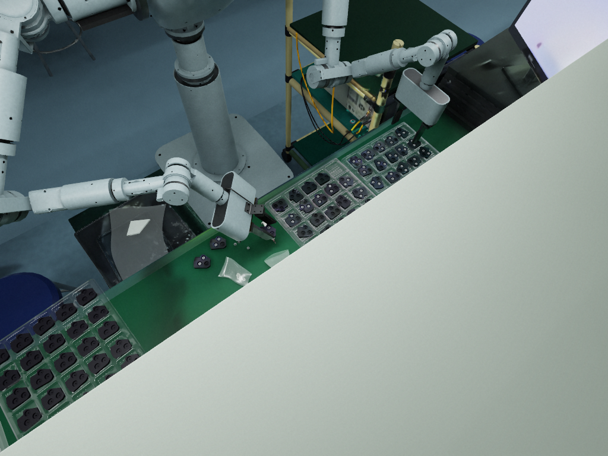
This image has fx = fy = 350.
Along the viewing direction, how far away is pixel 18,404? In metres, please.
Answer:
0.81 m.
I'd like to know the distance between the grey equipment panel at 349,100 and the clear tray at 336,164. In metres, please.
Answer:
0.38 m.
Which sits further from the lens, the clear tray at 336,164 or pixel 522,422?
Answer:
The clear tray at 336,164.
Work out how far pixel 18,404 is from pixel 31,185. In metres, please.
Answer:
1.60 m.
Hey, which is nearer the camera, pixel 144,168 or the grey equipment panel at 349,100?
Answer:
The grey equipment panel at 349,100.
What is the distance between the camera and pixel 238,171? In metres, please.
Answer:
1.65 m.
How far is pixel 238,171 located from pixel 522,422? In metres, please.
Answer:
1.49 m.
